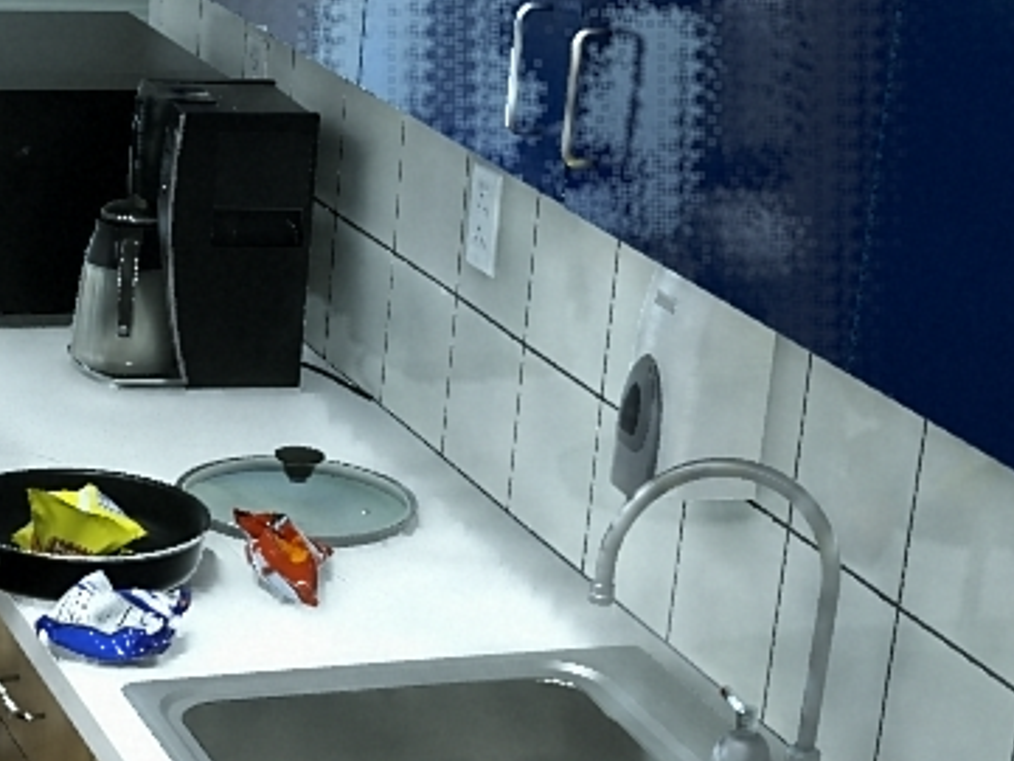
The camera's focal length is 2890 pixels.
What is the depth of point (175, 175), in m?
3.572
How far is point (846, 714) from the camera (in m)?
2.649
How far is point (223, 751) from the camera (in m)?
2.763
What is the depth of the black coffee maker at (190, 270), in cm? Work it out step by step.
Physical size ≈ 40.4 cm
Edge pixels: (182, 386), (206, 78)
Size in pixels = √((206 - 182)² + (386 - 78)²) = 309 px
Depth = focal length × physical size / size in pixels = 2890 × 40.4 / 309 = 377.9 cm
